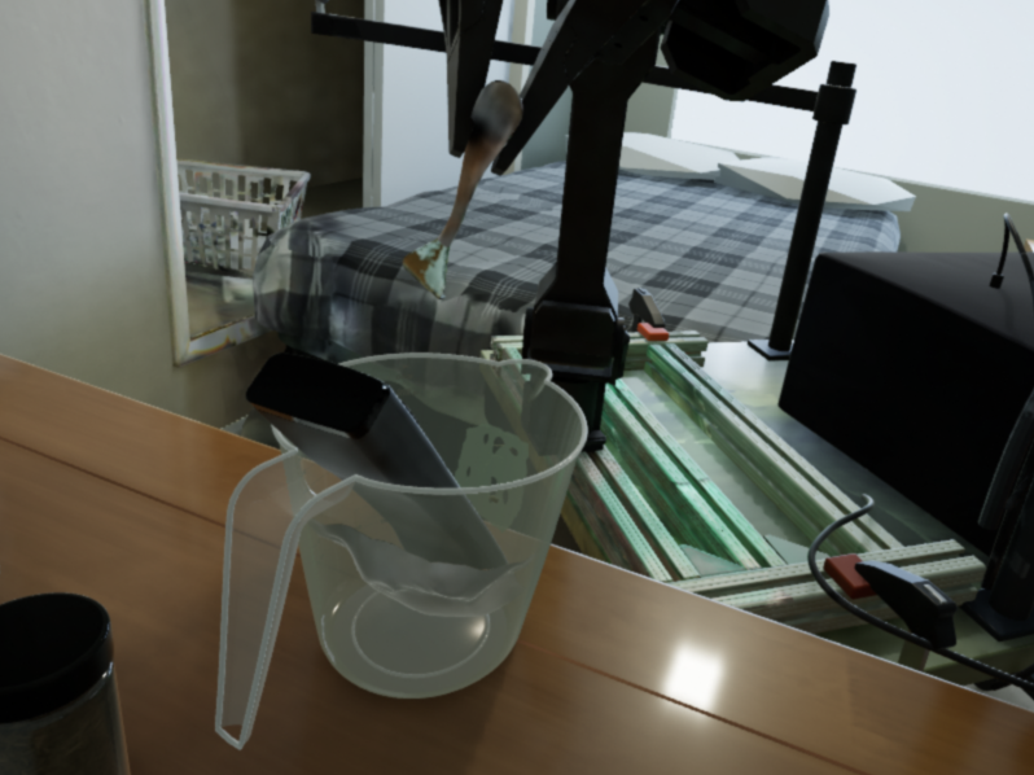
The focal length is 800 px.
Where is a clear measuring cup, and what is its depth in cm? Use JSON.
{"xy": [513, 456], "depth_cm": 41.9}
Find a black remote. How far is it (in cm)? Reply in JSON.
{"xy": [377, 439], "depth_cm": 27.5}
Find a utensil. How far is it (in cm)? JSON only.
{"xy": [481, 150], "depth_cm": 26.2}
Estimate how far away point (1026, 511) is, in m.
0.602
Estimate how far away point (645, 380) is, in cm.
98.7
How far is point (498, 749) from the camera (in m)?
0.339
